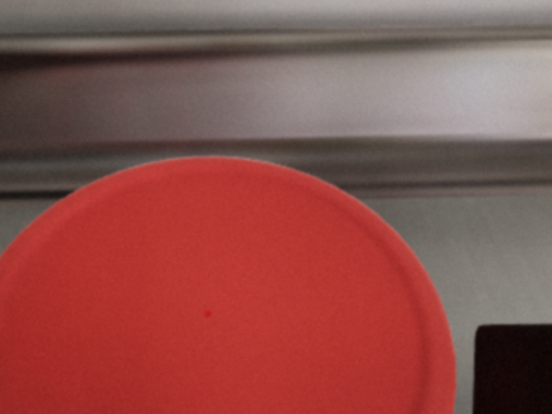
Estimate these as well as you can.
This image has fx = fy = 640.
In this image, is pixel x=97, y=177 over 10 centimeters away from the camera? yes
